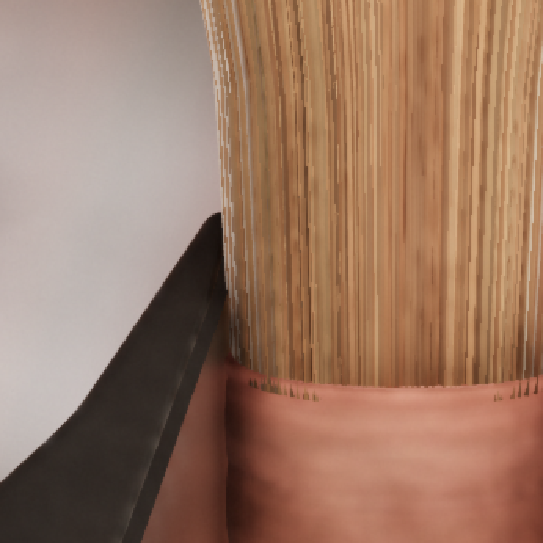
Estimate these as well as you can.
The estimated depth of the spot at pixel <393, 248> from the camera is 8.6 cm.
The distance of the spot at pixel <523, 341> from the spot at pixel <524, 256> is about 0.6 cm.
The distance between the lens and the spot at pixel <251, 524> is 9.5 cm.
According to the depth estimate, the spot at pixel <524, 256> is 8.7 cm from the camera.
